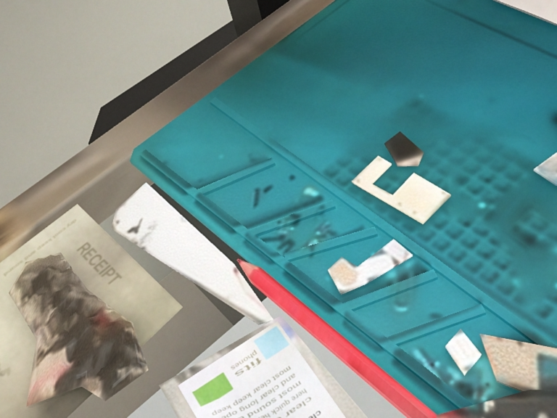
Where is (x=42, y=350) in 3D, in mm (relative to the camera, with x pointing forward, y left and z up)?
(294, 99, -60)

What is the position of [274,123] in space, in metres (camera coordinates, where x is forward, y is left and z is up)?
(0.353, 0.002, 0.043)

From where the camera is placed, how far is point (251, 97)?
0.368 metres

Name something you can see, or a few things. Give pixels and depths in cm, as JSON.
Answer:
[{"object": "white paper strip", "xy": [157, 228], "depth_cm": 32.5}, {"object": "long red bar", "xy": [376, 374], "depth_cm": 25.5}, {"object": "cream shield plate", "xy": [419, 205], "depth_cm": 30.2}, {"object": "crumpled dark scrap", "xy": [112, 350], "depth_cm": 28.8}]

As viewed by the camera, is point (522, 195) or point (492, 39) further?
point (492, 39)

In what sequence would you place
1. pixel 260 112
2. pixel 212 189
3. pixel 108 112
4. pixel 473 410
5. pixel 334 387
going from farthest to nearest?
pixel 108 112
pixel 260 112
pixel 212 189
pixel 334 387
pixel 473 410

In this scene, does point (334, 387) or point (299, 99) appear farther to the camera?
point (299, 99)

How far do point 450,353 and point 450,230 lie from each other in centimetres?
5.8

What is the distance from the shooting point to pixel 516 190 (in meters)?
0.300

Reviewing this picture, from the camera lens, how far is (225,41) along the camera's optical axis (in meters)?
1.303

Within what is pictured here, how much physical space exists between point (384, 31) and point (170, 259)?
17.4 cm

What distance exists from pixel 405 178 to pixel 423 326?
0.076 m

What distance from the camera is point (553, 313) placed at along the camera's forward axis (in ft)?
0.863

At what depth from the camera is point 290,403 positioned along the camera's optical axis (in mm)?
261

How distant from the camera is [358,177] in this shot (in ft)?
1.042

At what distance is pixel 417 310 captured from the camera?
27.4 cm

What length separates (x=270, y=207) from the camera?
320mm
